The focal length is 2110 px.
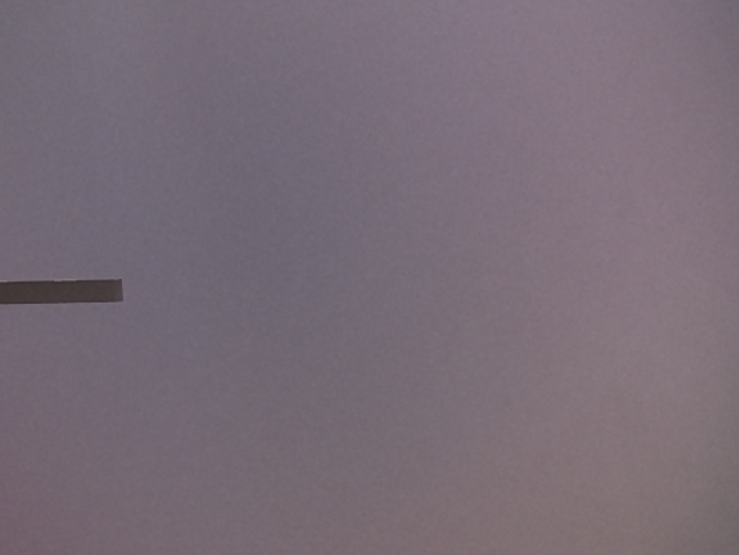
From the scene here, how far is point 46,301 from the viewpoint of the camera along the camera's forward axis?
320 millimetres

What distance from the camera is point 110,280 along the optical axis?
0.318 metres

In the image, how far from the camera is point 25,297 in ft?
1.049

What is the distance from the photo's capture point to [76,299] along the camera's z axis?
0.319 metres

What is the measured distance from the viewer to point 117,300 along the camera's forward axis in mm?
319

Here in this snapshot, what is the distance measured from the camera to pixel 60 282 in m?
0.319

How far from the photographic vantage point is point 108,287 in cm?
31.8
